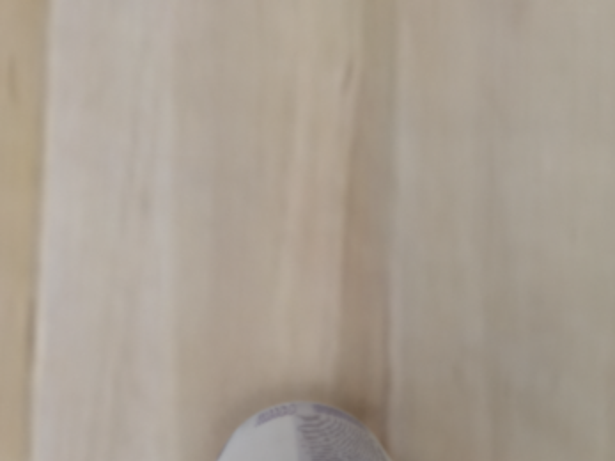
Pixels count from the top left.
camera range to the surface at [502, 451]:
339 mm
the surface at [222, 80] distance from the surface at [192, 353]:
79 mm
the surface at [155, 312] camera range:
338 mm
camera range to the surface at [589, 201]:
343 mm
